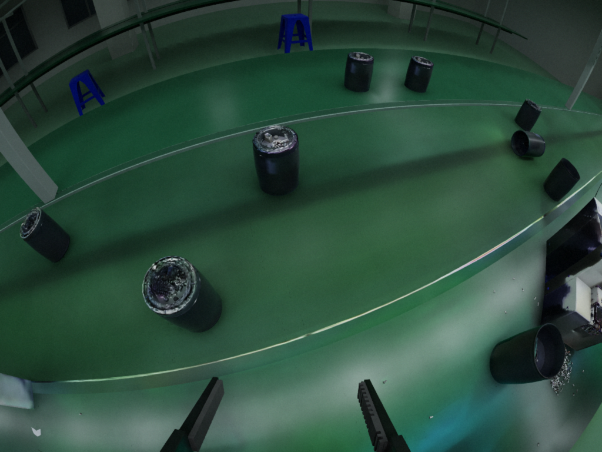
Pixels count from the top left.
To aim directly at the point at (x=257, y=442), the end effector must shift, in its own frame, down.
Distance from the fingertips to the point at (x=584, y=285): 0.45 m.
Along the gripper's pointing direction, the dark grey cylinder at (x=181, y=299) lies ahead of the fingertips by 0.09 m.
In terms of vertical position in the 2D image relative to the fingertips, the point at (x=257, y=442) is further down.
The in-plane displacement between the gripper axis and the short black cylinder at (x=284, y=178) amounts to 0.02 m to the left and 0.17 m up.
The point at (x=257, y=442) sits 0.17 m from the gripper's fingertips.
